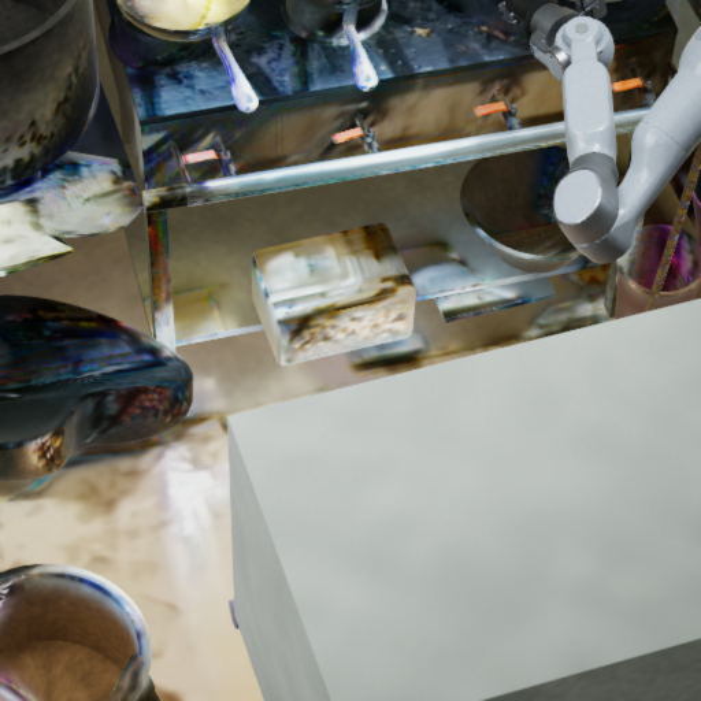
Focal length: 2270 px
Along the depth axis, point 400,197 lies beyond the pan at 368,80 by 85 cm.
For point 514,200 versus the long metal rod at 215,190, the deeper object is point 514,200.
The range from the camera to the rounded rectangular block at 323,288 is 421 cm.
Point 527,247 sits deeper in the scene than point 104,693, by 61 cm.
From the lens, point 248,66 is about 387 cm away.
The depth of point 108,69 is 441 cm.
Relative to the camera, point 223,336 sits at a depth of 434 cm.
